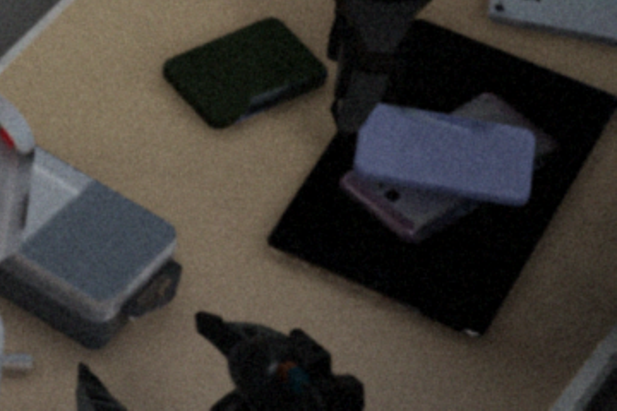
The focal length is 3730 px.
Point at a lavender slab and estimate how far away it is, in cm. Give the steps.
Position in the image: (403, 131)
Edge pixels: (356, 138), (532, 169)
Size in the image = sqrt((532 - 356)**2 + (169 - 138)**2) = 179 px
Physical size ~ 11.5 cm
Depth = focal length * physical size / size in the image = 3730 * 11.5 / 179 = 239.6 cm
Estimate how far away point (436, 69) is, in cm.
249.3
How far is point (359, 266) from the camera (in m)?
2.361
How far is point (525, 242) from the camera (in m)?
2.386
